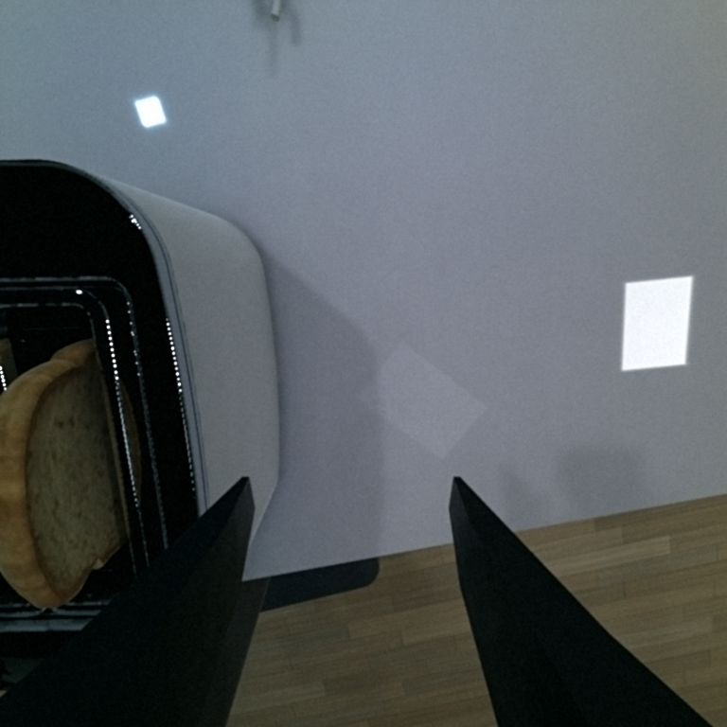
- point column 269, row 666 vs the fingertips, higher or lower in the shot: lower
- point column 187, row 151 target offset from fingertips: 138 mm left, 67 mm up and 293 mm forward
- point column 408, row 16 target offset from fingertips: 36 mm right, 156 mm up and 321 mm forward
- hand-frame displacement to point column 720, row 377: 330 mm right, 115 mm down and 246 mm forward
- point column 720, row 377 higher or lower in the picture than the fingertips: higher
